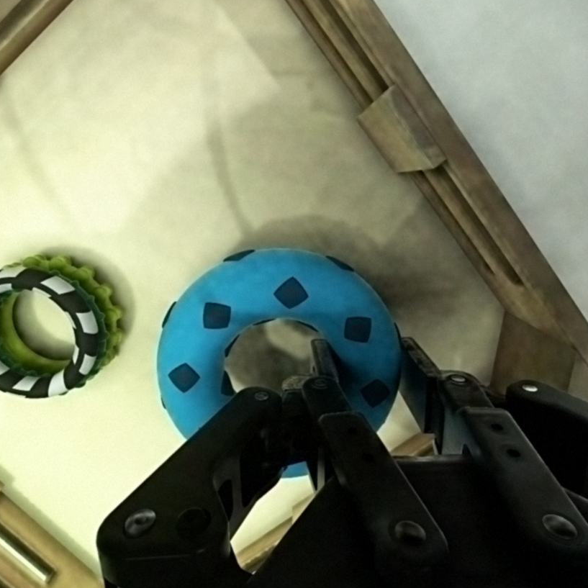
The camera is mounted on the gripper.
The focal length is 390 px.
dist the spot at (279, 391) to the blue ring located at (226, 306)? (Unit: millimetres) about 92 millimetres
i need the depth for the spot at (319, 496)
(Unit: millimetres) about 86 millimetres
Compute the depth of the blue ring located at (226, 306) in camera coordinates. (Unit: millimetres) about 136 millimetres
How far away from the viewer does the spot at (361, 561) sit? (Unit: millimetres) about 70 millimetres
